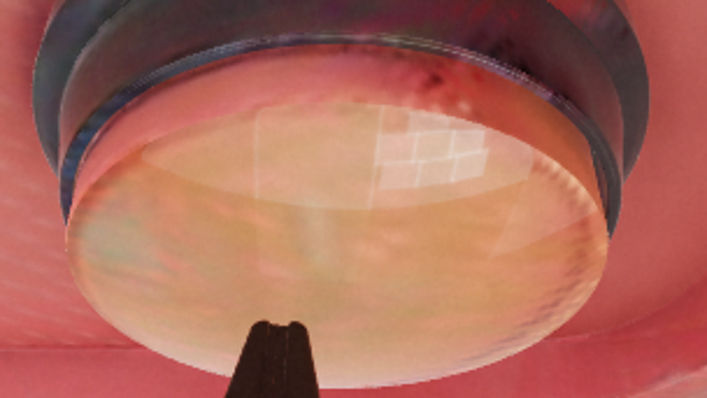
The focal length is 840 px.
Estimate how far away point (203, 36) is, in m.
0.090
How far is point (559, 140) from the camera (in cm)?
9.5
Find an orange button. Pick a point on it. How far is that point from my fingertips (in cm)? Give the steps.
Where the fingertips would meet: at (285, 356), depth ≈ 9.8 cm
Orange button: at (484, 103), depth ≈ 8.9 cm
Forward = object depth - fingertip depth = 8.9 - 9.8 = -0.9 cm
Right of the fingertips ≈ 2.2 cm
Down from the fingertips ≈ -2.8 cm
Distance = √(forward² + right² + down²) = √((-0.9)² + 2.2² + (-2.8)²) = 3.7 cm
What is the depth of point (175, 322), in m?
0.114
